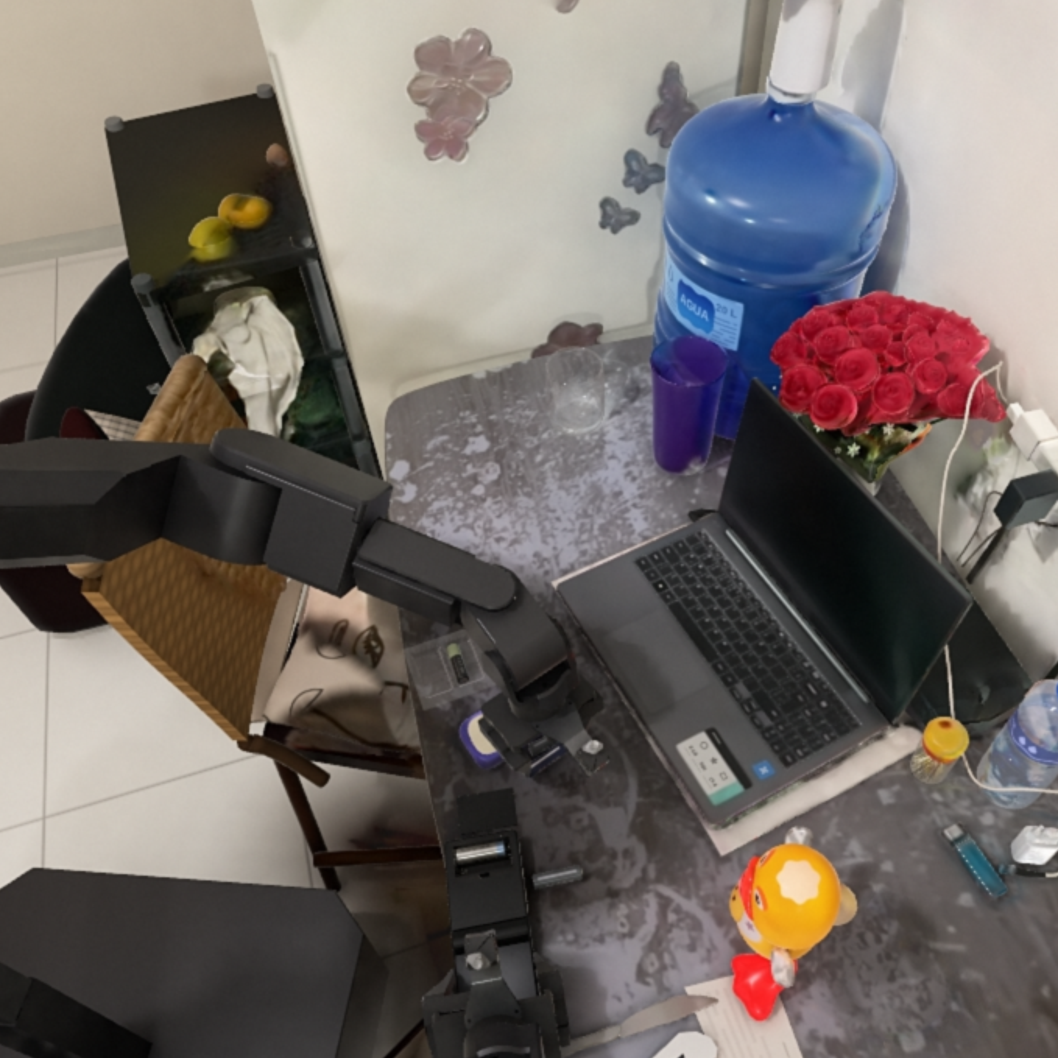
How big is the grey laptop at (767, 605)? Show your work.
True size: about 35.4 cm
Opposite edges: (644, 727), (877, 498)
Size in pixels = sqrt((877 - 644)^2 + (727 - 498)^2) = 327 px
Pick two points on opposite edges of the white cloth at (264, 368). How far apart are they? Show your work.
True size: about 20.6 cm
Opposite edges: (220, 311), (291, 403)
Size in pixels = sqrt((291 - 220)^2 + (403 - 311)^2) = 116 px
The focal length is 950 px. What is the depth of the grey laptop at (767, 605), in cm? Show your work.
Depth = focal length * true size / size in pixels = 950 * 35.4 / 327 = 102.8 cm
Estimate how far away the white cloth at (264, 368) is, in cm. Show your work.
Depth = focal length * true size / size in pixels = 950 * 20.6 / 116 = 168.7 cm
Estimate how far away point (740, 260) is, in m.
1.102
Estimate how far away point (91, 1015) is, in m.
1.182
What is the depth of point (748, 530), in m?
1.191
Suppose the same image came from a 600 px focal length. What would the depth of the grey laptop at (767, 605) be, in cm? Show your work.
Depth = focal length * true size / size in pixels = 600 * 35.4 / 327 = 65.0 cm
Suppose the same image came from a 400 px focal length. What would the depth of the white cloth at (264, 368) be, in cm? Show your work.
Depth = focal length * true size / size in pixels = 400 * 20.6 / 116 = 71.0 cm
